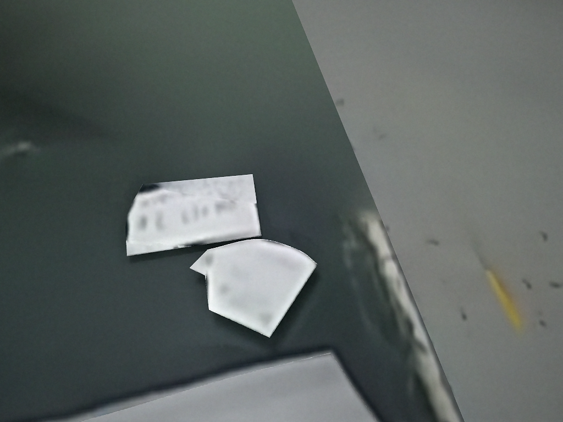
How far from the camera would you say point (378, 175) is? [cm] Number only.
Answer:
153
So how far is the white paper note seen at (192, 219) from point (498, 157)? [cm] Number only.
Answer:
141
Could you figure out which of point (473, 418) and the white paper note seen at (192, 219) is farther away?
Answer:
point (473, 418)
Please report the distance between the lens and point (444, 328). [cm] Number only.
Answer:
123
